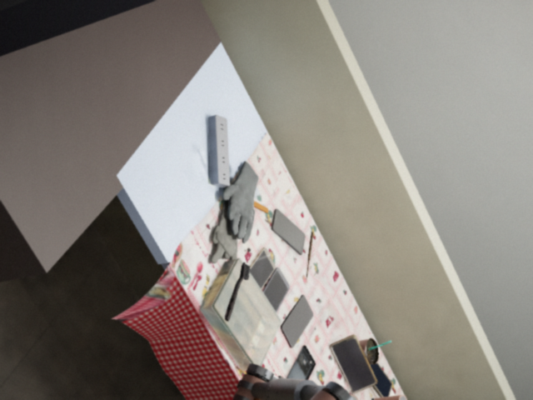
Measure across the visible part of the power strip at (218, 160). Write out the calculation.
Physical size ~ 19.5 cm
Edges: (217, 115), (220, 187)
Size in the image = sqrt((220 - 217)**2 + (187 - 115)**2) = 72 px
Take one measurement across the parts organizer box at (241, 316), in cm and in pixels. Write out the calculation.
Physical size ~ 25.1 cm
Edges: (215, 277), (267, 354)
Size in the image = sqrt((267 - 215)**2 + (354 - 277)**2) = 93 px
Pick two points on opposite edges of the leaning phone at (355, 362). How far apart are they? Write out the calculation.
Physical size ~ 8.4 cm
Edges: (340, 370), (366, 358)
Size in the image = sqrt((366 - 340)**2 + (370 - 358)**2) = 29 px
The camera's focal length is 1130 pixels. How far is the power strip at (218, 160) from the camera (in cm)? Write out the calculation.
Distance = focal length * physical size / size in the image = 1130 * 19.5 / 72 = 306.0 cm
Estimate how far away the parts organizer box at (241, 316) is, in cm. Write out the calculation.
Distance = focal length * physical size / size in the image = 1130 * 25.1 / 93 = 305.0 cm
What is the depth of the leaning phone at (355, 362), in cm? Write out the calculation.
Distance = focal length * physical size / size in the image = 1130 * 8.4 / 29 = 327.3 cm
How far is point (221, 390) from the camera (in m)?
3.00
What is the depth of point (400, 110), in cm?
422.6
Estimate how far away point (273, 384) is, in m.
2.49
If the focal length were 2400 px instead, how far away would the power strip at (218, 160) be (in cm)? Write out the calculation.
Distance = focal length * physical size / size in the image = 2400 * 19.5 / 72 = 650.0 cm
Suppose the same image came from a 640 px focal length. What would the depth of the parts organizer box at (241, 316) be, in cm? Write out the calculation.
Distance = focal length * physical size / size in the image = 640 * 25.1 / 93 = 172.7 cm
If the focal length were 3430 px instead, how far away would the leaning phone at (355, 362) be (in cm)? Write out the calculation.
Distance = focal length * physical size / size in the image = 3430 * 8.4 / 29 = 993.5 cm
